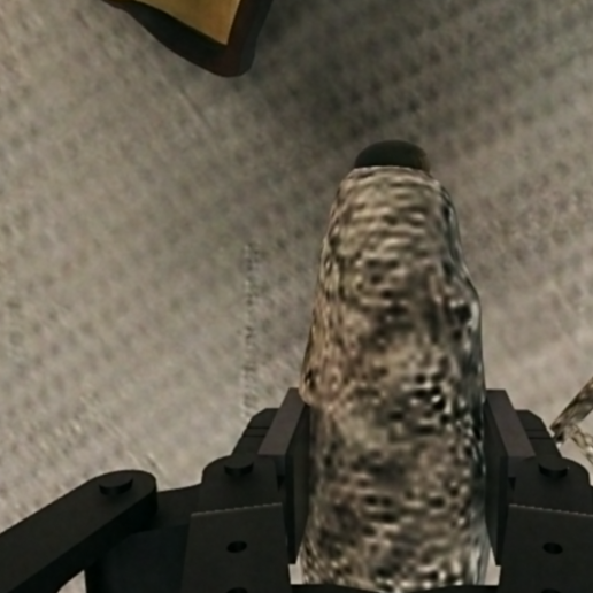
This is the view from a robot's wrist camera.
Depth-wise, which is further back, the surface at <506, 101> or the surface at <391, 254>?
surface at <506, 101>
I want to know how far the surface at <574, 590> is from the camera. (Unit: centimetres) A rough figure will do. Leave out the unit.
7
How far is the surface at <59, 55> from where the picture was taken (centimetres)? A rough figure will do. Leave out the unit.
24
Taking depth into account, what's the distance between the surface at <574, 590> and the surface at <391, 254> (centimetres)? A rough figure will do. Leave out the unit.
7
how far away is the surface at <588, 158> from the camera in this shot
(Unit: centimetres) A rough figure will do. Leave out the unit.
22
